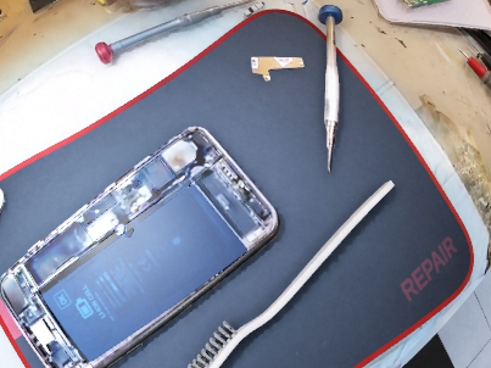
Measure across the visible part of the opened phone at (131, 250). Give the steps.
Real size ≈ 7.8 cm
Edge pixels: (91, 200), (180, 313)
Size in pixels = sqrt((180 - 91)^2 + (313 - 200)^2) = 144 px
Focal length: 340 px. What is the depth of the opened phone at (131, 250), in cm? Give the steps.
Depth = focal length * real size / size in pixels = 340 * 7.8 / 144 = 18.4 cm
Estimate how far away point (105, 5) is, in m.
0.18
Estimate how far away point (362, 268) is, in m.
0.18
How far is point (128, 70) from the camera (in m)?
0.21
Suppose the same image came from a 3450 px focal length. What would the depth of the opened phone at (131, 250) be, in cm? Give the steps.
Depth = focal length * real size / size in pixels = 3450 * 7.8 / 144 = 186.9 cm
